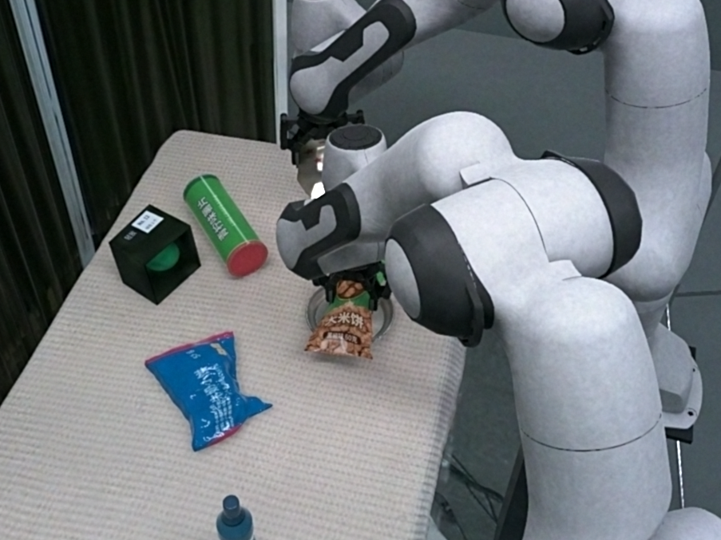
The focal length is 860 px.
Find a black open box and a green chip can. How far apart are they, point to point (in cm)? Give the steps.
Black open box: at (140, 237), depth ≈ 136.2 cm
Green chip can: at (218, 218), depth ≈ 142.2 cm
Difference across the image ≈ 11.8 cm
Depth difference = 142.2 - 136.2 = 6.0 cm
Total distance = sqrt(difference across the image^2 + depth difference^2) = sqrt(11.8^2 + 6.0^2) = 13.2 cm
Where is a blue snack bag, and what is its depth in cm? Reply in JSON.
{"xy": [197, 384], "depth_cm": 122.9}
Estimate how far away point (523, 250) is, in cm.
66.2
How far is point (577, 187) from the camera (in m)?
0.691
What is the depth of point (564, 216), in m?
0.675
